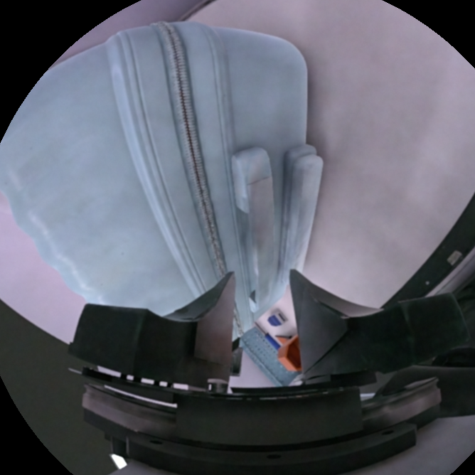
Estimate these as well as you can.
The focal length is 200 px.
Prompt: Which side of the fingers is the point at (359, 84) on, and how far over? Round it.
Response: 8cm right

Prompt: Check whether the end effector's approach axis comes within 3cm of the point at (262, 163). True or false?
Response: false

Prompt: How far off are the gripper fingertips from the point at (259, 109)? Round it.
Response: ~11cm

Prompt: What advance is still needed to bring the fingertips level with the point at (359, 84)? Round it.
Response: ~8cm

